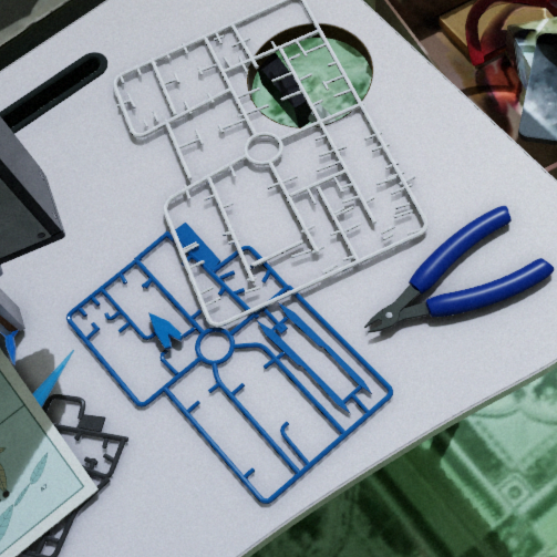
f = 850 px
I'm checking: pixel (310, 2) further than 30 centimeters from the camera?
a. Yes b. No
a.
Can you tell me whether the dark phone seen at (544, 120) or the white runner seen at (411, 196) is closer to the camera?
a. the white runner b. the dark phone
a.
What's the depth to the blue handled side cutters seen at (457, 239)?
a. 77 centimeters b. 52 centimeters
b.
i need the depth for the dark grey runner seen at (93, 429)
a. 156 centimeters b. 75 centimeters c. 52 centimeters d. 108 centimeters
c.
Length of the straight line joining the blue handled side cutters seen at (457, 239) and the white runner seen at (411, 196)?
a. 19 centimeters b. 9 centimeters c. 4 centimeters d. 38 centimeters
c.
